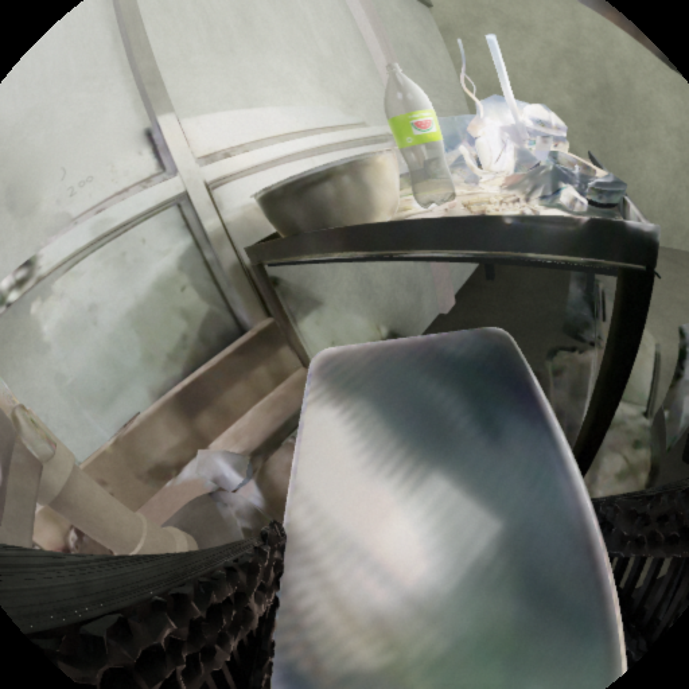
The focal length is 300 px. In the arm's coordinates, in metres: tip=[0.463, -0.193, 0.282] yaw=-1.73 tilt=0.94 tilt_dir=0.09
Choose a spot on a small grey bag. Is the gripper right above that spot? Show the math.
Small grey bag: at (228, 471)
Going straight down, the gripper lands at: (451, 610)
Gap right in the picture ≈ -0.282 m
Gap up in the picture ≈ 0.204 m
Picture right, in the arm's axes = (cos(yaw), sin(yaw)) = (cos(-1.73), sin(-1.73)) = (-0.159, -0.987)
Picture up, in the arm's axes = (-sin(yaw), cos(yaw)) = (0.987, -0.159)
Move = gap right × picture right + gap up × picture up = -0.282 × (-0.159, -0.987) + 0.204 × (0.987, -0.159) = (0.246, 0.246) m
Target = tip + move = (0.463, -0.193) + (0.246, 0.246) = (0.709, 0.053) m
Length of the move = √(0.246² + 0.246²) = 0.348 m
Lined up (within 0.02 m)? 0.348 ≥ 0.02, so no
